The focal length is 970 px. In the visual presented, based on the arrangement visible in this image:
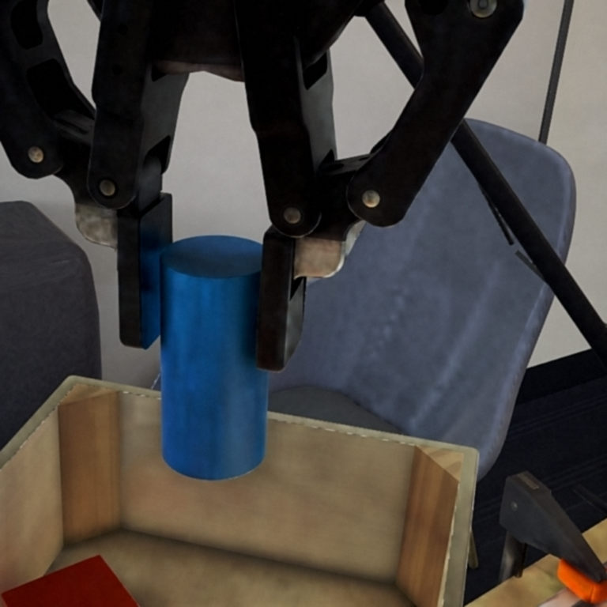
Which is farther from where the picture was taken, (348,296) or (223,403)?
(348,296)

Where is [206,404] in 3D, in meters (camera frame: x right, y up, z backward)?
(-0.025, -0.026, -0.249)

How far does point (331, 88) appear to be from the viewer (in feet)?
0.766

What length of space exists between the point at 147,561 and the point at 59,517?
32mm

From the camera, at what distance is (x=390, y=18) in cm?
86.5

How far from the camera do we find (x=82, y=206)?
0.785 ft

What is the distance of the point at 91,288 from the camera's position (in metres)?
1.361

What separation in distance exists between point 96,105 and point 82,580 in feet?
0.424

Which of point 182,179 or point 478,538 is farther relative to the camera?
point 478,538

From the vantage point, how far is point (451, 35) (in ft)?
0.643

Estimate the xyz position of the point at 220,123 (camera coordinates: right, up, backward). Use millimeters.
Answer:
(-140, 303, -1624)

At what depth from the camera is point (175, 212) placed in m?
1.644

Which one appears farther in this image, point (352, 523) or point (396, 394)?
point (396, 394)

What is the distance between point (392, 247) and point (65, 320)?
0.714m

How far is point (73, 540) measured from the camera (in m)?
0.320

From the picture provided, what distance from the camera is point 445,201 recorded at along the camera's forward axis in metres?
1.780

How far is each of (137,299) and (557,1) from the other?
1902mm
